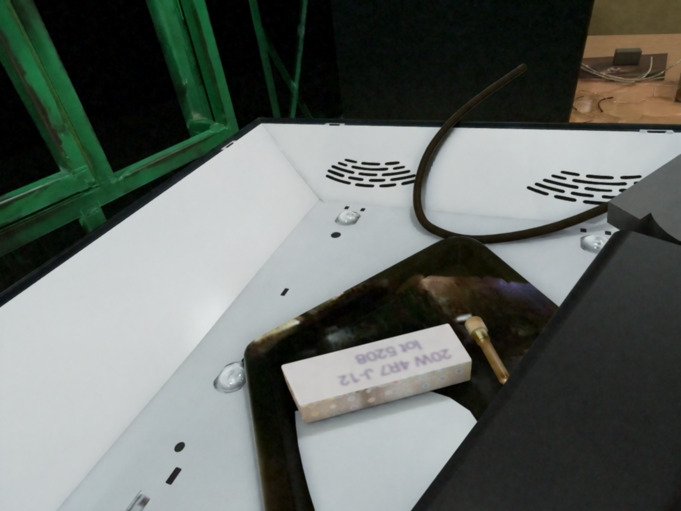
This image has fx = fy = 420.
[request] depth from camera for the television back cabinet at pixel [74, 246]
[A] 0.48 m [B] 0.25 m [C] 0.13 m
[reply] [B]
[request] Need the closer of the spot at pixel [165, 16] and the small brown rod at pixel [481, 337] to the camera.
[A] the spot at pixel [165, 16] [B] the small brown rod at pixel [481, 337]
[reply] [B]
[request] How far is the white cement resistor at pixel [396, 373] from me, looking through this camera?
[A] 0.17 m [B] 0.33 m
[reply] [A]
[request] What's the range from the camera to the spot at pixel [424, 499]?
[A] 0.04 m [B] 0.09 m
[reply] [B]
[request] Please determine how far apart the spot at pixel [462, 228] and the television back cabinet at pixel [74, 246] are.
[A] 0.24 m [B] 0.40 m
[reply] [A]
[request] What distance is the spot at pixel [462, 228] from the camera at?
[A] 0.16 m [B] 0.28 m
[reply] [B]
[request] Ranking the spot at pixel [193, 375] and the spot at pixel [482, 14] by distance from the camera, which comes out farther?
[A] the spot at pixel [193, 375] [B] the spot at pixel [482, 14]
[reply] [B]
